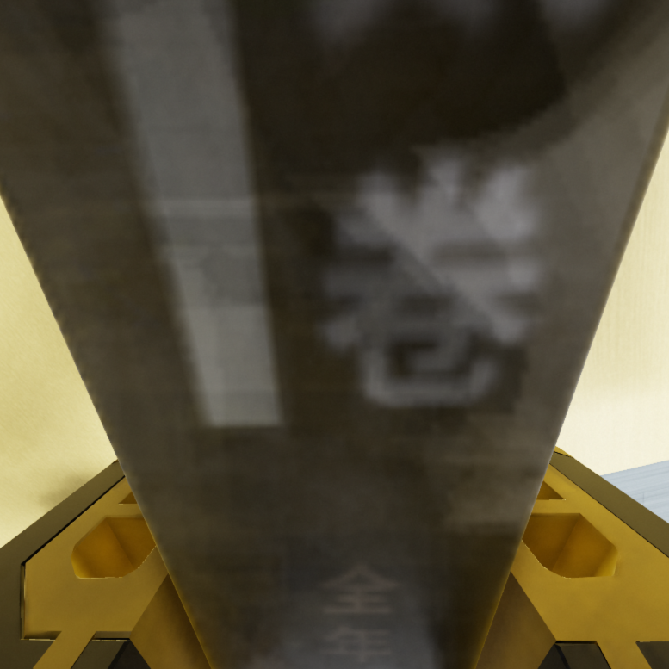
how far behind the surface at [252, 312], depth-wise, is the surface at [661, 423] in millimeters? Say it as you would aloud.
two hundred eighty-two millimetres
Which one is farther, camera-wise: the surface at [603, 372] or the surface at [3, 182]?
the surface at [603, 372]
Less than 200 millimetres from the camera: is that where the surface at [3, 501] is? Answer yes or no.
no
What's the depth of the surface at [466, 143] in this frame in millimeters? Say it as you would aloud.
sixteen millimetres
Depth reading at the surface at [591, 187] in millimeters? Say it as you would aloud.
seventeen millimetres
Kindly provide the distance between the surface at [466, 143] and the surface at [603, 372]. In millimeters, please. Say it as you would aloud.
three hundred thirty-nine millimetres
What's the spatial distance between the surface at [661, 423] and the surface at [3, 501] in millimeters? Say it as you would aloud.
six hundred forty millimetres
